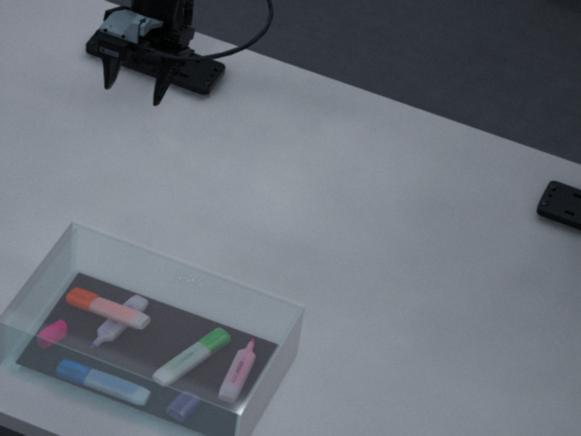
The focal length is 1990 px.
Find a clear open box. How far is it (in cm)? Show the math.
Pixel: (101, 328)
Edge pixels: (19, 290), (279, 387)
Size in the image = √((279 − 19)² + (387 − 290)²) = 278 px
Real size ≈ 33.6 cm
Depth = focal length × real size ÷ size in the image = 1990 × 33.6 ÷ 278 = 240.5 cm
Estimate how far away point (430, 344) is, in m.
2.548
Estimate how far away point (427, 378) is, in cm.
250.3
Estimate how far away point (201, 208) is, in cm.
268.8
